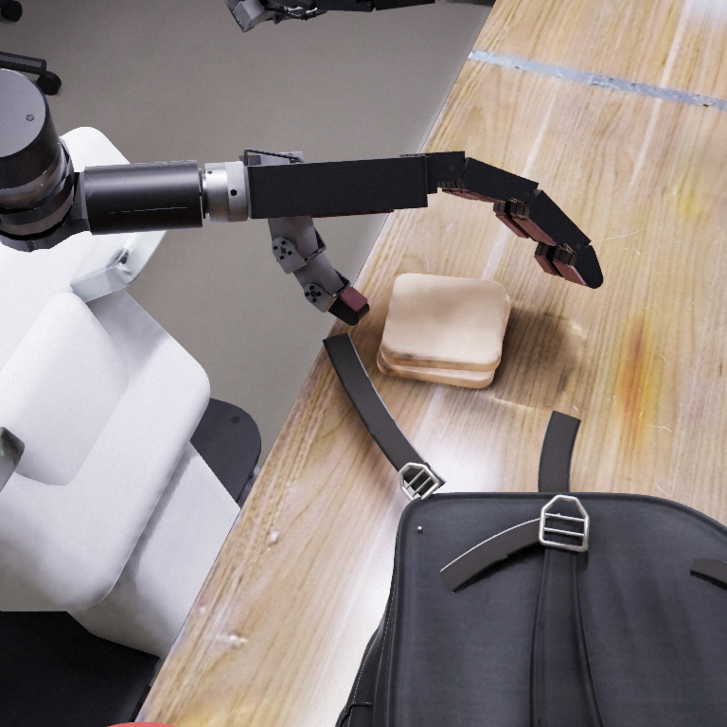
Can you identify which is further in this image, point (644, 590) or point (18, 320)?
point (18, 320)

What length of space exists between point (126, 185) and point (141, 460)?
39.8 centimetres

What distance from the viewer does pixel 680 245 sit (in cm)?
94.6

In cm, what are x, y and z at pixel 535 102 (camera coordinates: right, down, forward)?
(18.7, -28.3, 108.2)

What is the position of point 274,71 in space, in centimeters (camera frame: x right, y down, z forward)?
(-22.7, -74.8, 255.3)

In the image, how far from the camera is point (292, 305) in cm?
206.6

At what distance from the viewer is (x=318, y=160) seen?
233.9 cm

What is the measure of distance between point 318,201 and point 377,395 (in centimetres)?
16.4

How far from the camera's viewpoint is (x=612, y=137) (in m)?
1.044

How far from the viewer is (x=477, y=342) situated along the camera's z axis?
84.3 centimetres

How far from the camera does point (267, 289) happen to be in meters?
2.095

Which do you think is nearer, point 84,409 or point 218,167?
point 218,167

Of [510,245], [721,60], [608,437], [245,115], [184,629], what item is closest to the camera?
[184,629]

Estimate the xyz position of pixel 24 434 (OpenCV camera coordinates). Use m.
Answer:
(-0.313, 0.066, 0.919)

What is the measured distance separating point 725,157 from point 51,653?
0.950 meters

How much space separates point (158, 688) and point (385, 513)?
21.1cm

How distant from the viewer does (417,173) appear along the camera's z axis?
72.7cm

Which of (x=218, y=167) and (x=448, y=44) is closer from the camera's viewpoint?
(x=218, y=167)

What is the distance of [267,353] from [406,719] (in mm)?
1422

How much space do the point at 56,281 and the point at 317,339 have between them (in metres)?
1.051

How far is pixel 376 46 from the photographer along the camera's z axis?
102.59 inches

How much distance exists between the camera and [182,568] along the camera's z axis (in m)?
1.129

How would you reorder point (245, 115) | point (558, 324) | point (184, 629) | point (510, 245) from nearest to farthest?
1. point (184, 629)
2. point (558, 324)
3. point (510, 245)
4. point (245, 115)
